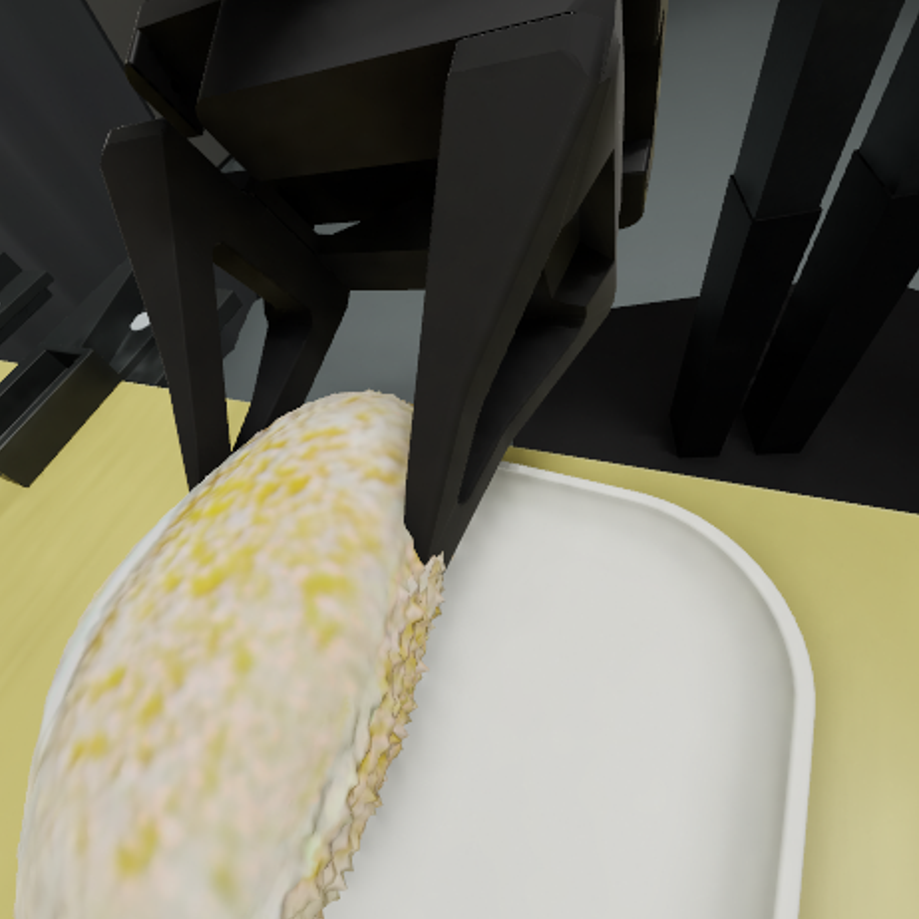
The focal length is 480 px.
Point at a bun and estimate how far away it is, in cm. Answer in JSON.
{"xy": [245, 820], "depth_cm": 6.0}
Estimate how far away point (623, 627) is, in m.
0.13
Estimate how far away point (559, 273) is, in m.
0.10
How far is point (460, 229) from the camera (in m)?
0.07
